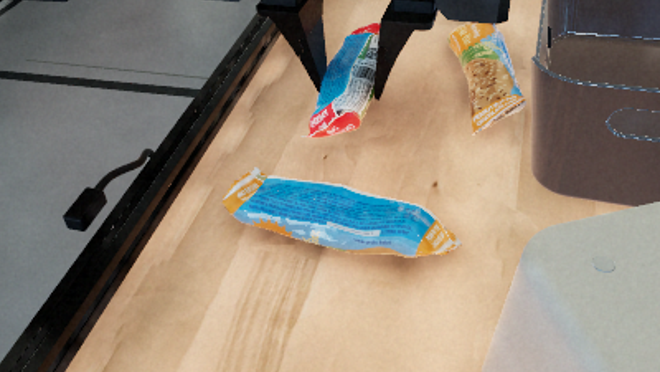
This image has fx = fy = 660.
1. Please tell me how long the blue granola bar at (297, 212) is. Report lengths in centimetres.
Approximately 12.3 cm.
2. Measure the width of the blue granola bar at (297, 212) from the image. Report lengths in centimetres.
Approximately 3.5 cm.
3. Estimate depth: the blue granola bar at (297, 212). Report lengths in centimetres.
Approximately 35.0 cm.
